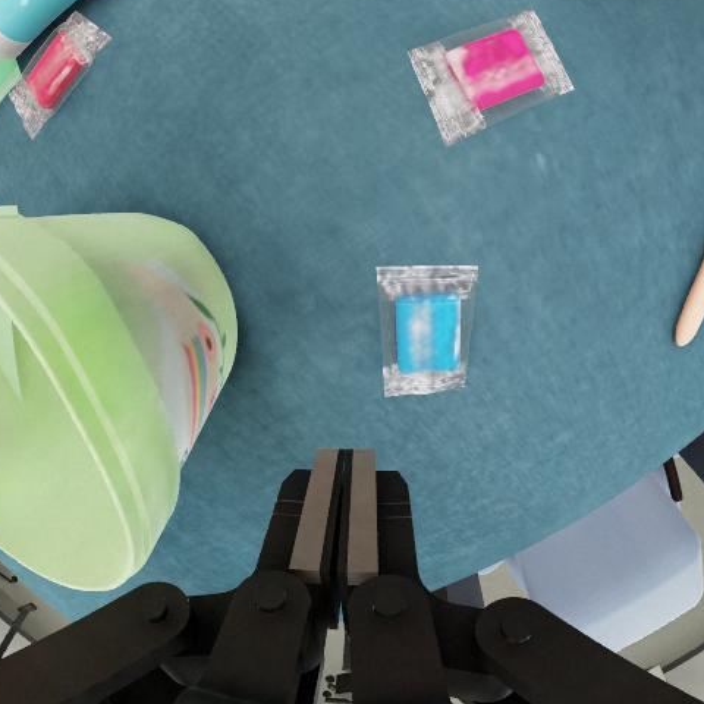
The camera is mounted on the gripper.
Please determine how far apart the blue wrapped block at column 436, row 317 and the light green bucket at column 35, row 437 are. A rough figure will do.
The distance from the blue wrapped block at column 436, row 317 to the light green bucket at column 35, row 437 is 21 cm.

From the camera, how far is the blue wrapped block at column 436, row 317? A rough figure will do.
The camera depth at the blue wrapped block at column 436, row 317 is 18 cm.

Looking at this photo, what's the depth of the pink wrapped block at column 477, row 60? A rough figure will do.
The pink wrapped block at column 477, row 60 appears at a camera distance of 13 cm.

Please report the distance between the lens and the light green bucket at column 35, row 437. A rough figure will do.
The light green bucket at column 35, row 437 lies at roughly 16 cm from the camera.

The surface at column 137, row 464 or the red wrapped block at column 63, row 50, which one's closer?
Comparing the red wrapped block at column 63, row 50 with the surface at column 137, row 464, the nearer to the camera is the surface at column 137, row 464.

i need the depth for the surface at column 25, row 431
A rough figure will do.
From the lens, the surface at column 25, row 431 is about 16 cm away.

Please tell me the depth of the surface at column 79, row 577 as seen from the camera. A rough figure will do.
The surface at column 79, row 577 lies at roughly 11 cm from the camera.

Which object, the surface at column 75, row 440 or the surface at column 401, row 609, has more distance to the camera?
From the camera's viewpoint, the farther of the surface at column 75, row 440 and the surface at column 401, row 609 is the surface at column 75, row 440.

